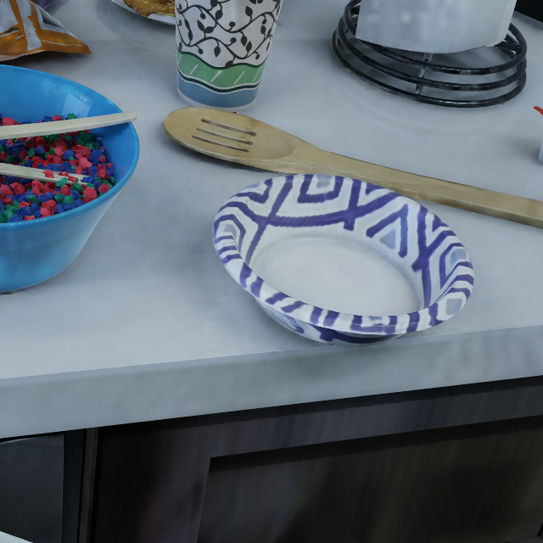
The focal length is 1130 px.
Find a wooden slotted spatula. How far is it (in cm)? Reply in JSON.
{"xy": [260, 142], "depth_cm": 79.0}
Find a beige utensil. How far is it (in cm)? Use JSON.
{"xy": [23, 131], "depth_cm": 65.8}
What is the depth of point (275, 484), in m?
0.739
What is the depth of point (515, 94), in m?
0.917
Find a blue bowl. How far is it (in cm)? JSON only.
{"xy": [41, 246], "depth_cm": 59.7}
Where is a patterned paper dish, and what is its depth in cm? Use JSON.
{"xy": [314, 227], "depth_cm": 70.8}
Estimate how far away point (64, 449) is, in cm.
73.5
